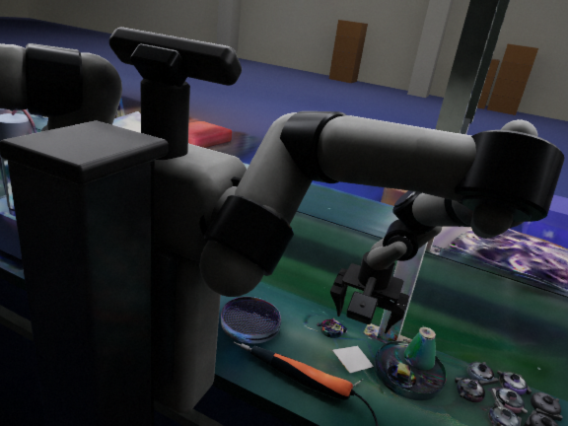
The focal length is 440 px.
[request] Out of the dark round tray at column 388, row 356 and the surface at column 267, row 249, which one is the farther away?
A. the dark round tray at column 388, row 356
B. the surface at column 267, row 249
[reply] A.
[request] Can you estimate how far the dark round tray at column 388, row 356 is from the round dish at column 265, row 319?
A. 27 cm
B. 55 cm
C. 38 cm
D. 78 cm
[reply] A.
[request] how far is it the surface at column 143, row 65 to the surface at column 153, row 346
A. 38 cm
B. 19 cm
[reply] A.
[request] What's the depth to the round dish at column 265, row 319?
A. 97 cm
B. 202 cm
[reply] A.
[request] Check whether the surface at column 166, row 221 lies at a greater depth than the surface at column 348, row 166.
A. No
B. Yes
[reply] B.
